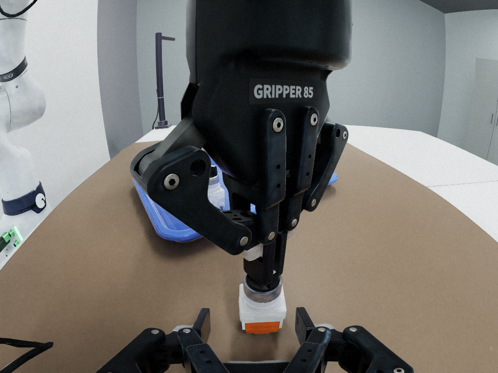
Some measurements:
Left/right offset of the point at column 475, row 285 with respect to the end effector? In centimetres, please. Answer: 28.4 cm right
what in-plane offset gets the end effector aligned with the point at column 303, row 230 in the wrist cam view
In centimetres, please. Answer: 7.2 cm right, 5.6 cm up
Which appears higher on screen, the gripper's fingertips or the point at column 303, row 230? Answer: the point at column 303, row 230
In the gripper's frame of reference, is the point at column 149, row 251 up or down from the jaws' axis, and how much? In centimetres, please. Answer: 3.2 cm up
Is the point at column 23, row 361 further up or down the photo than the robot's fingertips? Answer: down
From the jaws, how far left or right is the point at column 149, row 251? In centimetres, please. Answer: 13.0 cm left
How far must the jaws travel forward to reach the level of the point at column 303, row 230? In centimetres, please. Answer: 14.0 cm
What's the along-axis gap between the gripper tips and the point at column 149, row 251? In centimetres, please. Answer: 10.0 cm
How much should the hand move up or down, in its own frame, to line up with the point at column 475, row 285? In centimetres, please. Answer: 2.0 cm down
